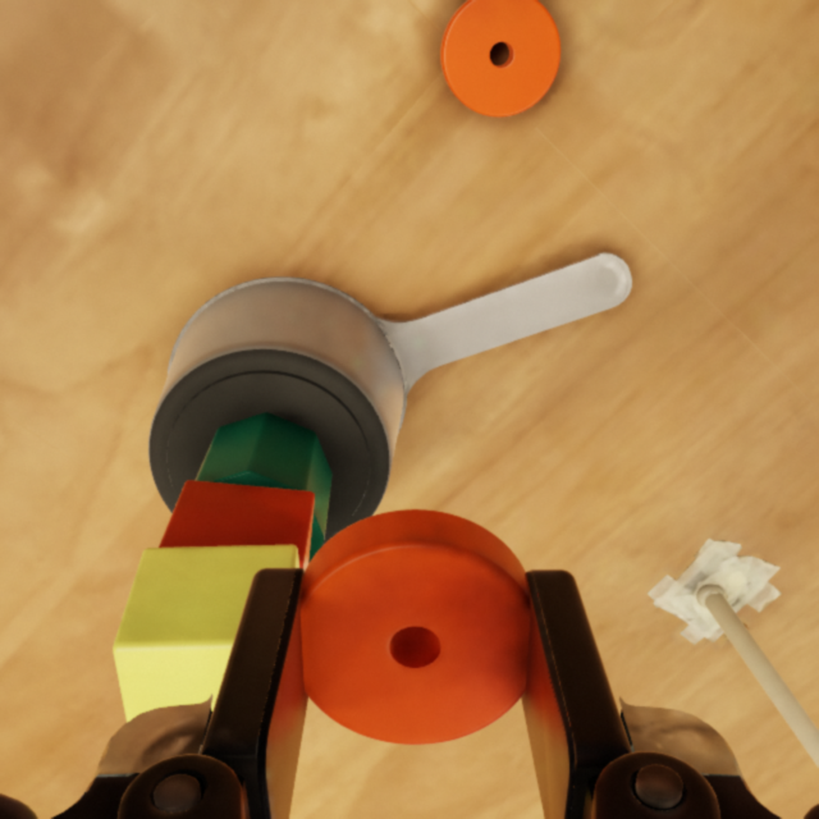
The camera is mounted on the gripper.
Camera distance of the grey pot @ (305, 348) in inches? 10.2
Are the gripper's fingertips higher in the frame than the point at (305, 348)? no
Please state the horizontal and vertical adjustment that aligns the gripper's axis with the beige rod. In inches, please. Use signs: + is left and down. [-5.3, 5.5]
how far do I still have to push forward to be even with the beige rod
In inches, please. 4.6
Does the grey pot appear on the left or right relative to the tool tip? left
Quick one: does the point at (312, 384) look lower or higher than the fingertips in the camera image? higher
